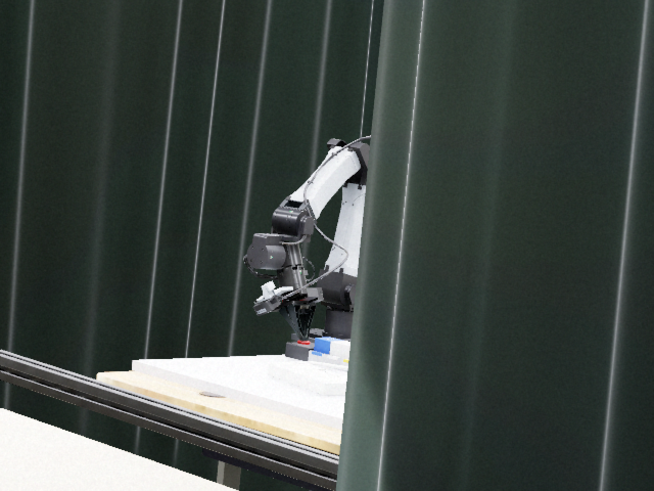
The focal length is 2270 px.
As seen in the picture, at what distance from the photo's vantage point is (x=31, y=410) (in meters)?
5.406

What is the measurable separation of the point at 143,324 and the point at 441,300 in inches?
115.65

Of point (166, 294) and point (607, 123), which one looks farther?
point (166, 294)

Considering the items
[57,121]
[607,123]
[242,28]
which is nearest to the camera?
[607,123]

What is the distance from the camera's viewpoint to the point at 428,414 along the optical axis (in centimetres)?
271.9

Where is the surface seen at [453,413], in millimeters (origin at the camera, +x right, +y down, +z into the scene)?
(150, 200, 2703)

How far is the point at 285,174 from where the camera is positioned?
5.852 metres

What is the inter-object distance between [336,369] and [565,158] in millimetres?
2016

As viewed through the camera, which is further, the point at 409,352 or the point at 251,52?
the point at 251,52

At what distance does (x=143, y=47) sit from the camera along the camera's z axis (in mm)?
5501

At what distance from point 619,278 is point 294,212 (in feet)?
6.824

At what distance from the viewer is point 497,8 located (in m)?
2.656

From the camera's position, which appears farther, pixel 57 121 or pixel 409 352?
pixel 57 121

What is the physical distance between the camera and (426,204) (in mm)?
2714

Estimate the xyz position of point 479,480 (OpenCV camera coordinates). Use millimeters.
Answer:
(181, 277, 2685)

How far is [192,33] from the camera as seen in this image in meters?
5.604

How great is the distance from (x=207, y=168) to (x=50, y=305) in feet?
1.918

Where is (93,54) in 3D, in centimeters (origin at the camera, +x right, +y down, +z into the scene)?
(-55.0, -44.9, 535.2)

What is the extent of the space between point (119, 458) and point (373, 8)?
338.1cm

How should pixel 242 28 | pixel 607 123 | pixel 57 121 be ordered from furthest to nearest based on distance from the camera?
pixel 242 28
pixel 57 121
pixel 607 123

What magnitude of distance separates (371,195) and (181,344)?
2.835 meters

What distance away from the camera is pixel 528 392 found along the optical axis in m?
2.655

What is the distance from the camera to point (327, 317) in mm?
4892
